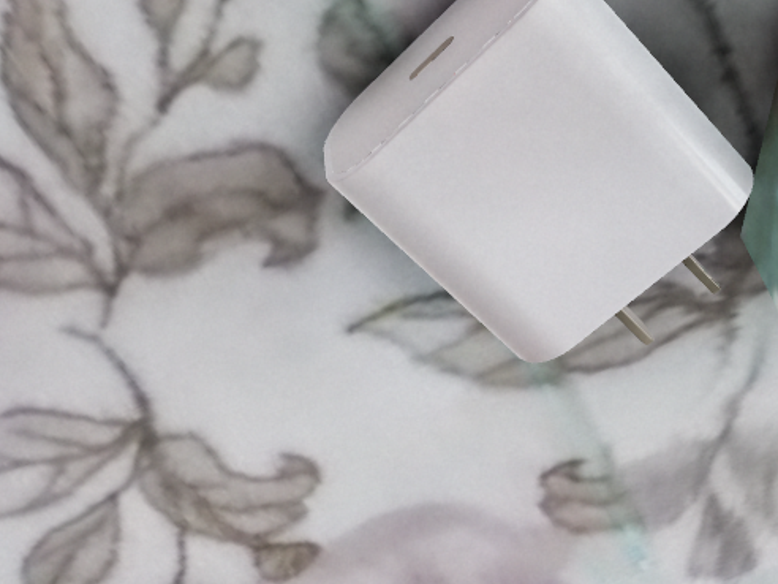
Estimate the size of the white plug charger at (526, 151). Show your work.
Physical span ≈ 4.9 cm
Edges: (417, 39), (654, 282)
Apparent span = √((654 − 417)² + (282 − 39)²) = 339 px
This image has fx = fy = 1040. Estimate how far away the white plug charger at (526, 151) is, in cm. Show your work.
Distance = focal length × physical span / apparent span = 1040 × 4.9 / 339 = 15.0 cm
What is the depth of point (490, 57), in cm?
13.1
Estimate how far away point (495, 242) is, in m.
0.143
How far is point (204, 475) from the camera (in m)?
0.198
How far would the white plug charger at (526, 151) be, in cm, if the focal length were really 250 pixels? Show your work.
Distance = focal length × physical span / apparent span = 250 × 4.9 / 339 = 3.6 cm
